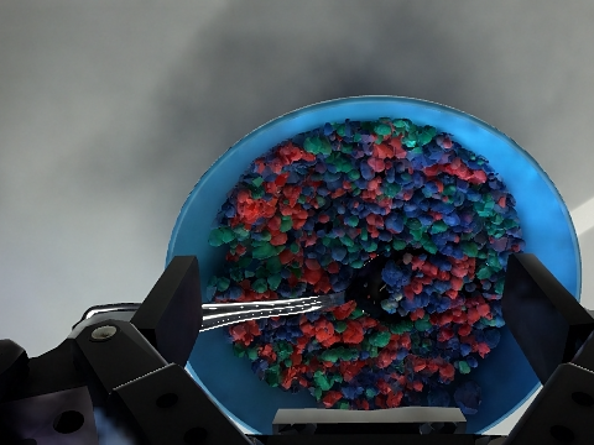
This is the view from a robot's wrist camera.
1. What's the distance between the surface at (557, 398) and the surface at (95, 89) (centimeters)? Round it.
Roughly 25 centimeters.
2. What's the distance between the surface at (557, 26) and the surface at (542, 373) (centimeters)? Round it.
Roughly 18 centimeters.
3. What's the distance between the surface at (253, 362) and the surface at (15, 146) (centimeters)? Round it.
Roughly 16 centimeters.
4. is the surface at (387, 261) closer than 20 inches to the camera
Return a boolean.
True
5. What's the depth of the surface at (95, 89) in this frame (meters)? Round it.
Roughly 0.26 meters.
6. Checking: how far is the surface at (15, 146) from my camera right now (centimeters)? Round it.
Roughly 27 centimeters.
